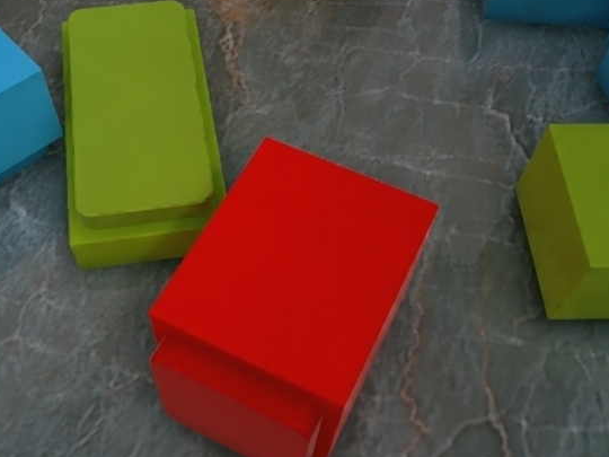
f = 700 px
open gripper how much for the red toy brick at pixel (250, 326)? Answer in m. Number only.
0.032
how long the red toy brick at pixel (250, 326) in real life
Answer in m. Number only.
0.050
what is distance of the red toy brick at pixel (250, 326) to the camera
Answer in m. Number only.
0.101
